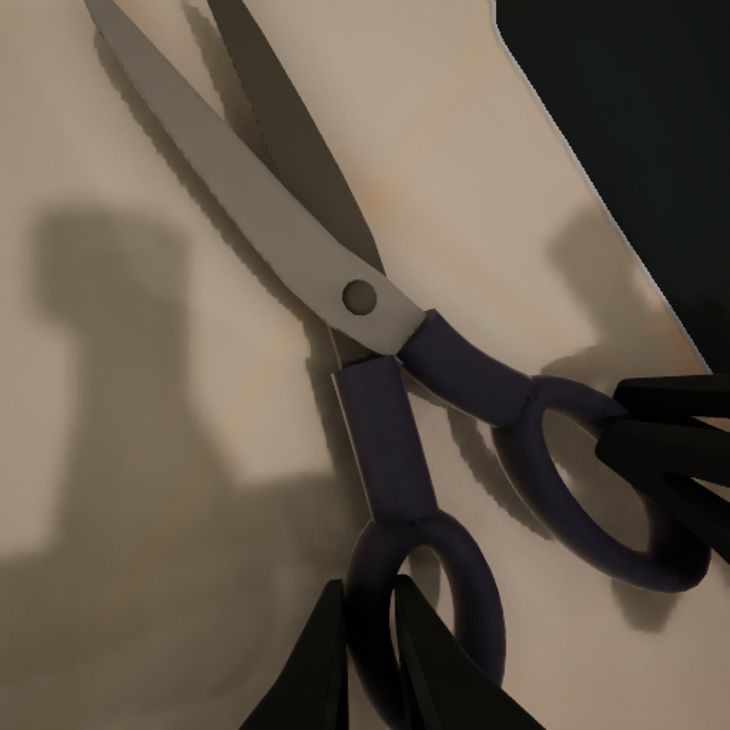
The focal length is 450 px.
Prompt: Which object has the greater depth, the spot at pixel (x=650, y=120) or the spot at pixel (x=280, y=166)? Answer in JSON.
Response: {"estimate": "spot at pixel (x=650, y=120)"}

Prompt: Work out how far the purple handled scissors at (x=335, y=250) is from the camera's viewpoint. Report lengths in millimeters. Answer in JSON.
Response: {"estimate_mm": 100}

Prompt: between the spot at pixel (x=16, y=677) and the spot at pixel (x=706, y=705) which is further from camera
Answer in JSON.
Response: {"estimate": "spot at pixel (x=706, y=705)"}

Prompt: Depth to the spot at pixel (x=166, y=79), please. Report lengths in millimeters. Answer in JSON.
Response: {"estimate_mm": 92}

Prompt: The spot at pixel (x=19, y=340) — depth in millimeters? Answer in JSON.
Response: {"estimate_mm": 102}

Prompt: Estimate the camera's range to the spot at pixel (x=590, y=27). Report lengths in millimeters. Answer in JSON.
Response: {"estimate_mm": 162}

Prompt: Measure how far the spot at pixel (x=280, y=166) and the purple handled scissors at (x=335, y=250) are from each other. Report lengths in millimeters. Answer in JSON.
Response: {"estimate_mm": 22}

